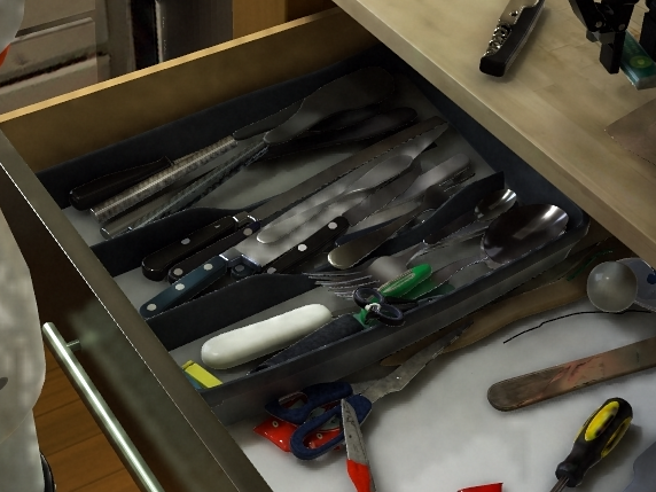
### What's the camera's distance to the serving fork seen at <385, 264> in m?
1.169

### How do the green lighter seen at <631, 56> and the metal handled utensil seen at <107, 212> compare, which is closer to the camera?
green lighter

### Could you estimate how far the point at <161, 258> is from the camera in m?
1.167

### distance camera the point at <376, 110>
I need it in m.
1.349

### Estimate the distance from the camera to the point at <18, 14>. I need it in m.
0.531

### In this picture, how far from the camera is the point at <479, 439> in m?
1.056

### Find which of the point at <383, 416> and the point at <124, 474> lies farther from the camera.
point at <124, 474>

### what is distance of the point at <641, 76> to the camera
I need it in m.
0.986

